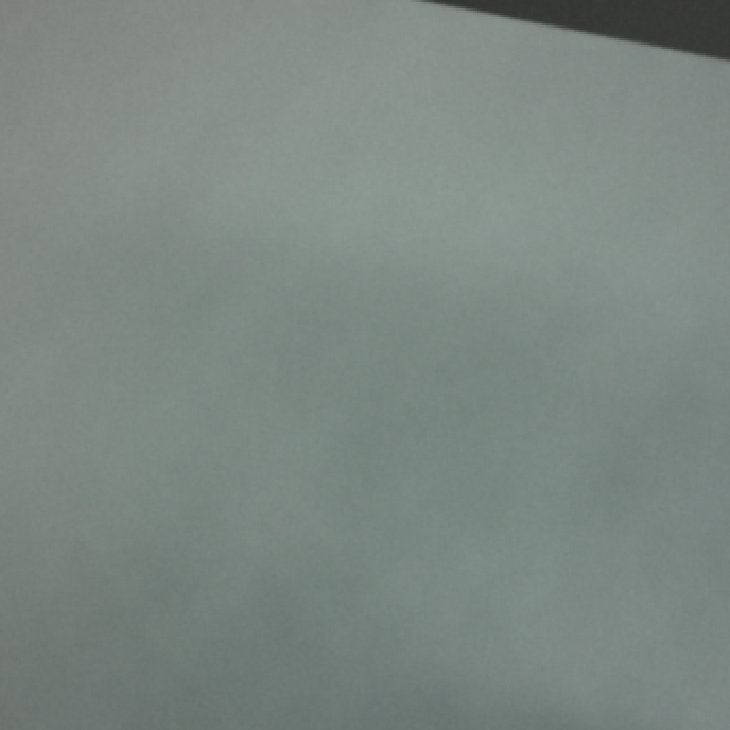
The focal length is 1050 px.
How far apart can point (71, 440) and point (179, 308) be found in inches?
1.93

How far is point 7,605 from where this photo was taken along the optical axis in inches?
10.49

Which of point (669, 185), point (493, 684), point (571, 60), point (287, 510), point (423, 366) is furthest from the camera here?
point (571, 60)

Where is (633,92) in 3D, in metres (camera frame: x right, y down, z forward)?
(0.088, -0.089, 0.347)

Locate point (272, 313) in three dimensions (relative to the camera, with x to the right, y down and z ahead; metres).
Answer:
(-0.027, -0.015, 0.307)

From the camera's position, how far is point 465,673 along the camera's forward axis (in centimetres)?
26.0

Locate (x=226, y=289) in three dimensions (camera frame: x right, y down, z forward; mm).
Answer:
(-40, -22, 310)

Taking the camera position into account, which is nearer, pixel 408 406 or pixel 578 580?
pixel 578 580

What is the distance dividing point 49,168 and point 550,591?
0.196 meters

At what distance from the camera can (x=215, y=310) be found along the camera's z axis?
0.307 meters

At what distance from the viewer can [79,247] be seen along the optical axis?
31.6 centimetres

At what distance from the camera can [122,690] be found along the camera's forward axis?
0.257m

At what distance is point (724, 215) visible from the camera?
1.069 feet

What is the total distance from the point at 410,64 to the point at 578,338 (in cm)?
11.2

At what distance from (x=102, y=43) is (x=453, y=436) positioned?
0.578 ft

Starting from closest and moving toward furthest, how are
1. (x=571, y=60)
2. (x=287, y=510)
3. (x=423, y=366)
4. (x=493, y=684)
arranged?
(x=493, y=684) < (x=287, y=510) < (x=423, y=366) < (x=571, y=60)

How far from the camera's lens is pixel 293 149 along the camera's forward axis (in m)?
0.334

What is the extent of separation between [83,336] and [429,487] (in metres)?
0.107

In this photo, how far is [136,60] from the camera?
1.144ft

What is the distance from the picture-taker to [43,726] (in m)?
0.253

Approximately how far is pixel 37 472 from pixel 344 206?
4.70 inches
